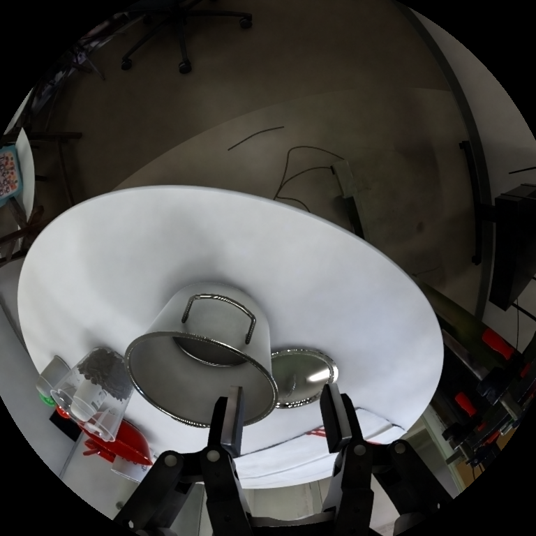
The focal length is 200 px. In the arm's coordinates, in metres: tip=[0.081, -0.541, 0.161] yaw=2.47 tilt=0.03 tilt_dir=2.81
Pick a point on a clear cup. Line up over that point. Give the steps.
Clear cup: pixel (109, 390)
Going straight down, the gripper lands at: (275, 328)
Error right in the image ~ -0.161 m
Error up in the image ~ -0.054 m
Image right, in the arm's axes = (cos(yaw), sin(yaw)) = (cos(2.47), sin(2.47)) = (-0.783, 0.622)
Image up, in the arm's axes = (-sin(yaw), cos(yaw)) = (-0.622, -0.783)
Move = error right * image right + error up * image up = -0.161 * (-0.783, 0.622) + (-0.054) * (-0.622, -0.783) = (0.160, -0.058) m
Goal = tip + move = (0.081, -0.541) + (0.160, -0.058) = (0.241, -0.599) m
Length of the move = sqrt(0.160**2 + (-0.058)**2) = 0.170 m
Lined up to begin with (within 0.02 m)? 0.170 >= 0.02, so no
